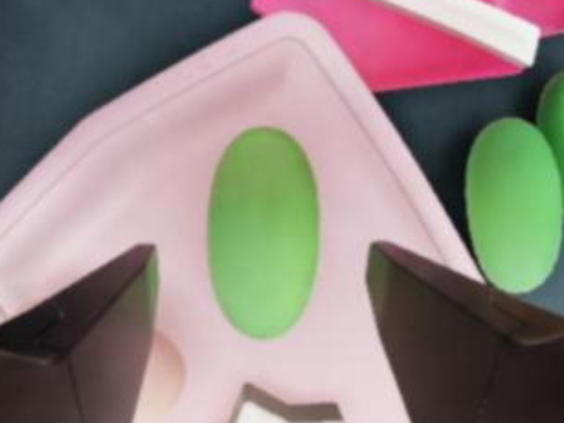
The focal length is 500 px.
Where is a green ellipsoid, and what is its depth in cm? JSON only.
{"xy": [241, 232], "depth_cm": 13.2}
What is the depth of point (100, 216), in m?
0.156
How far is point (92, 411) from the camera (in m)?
0.064
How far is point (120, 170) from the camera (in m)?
0.155
